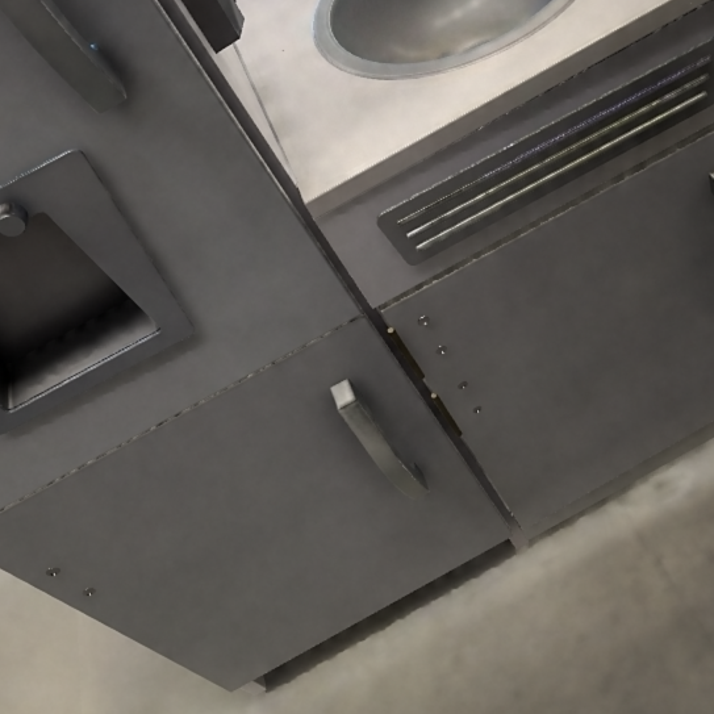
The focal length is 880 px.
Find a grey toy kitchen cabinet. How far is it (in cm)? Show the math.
Position in the image: (307, 517)
Edge pixels: (88, 615), (438, 422)
Apparent size = √((438 - 88)² + (615 - 422)²) = 400 px
Real size ≈ 25.1 cm
Distance = focal length × real size / apparent size = 880 × 25.1 / 400 = 55.2 cm
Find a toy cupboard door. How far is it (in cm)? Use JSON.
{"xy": [666, 299], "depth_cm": 55.5}
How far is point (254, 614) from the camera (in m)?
0.621
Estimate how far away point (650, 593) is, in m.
0.666
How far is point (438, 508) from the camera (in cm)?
61.7
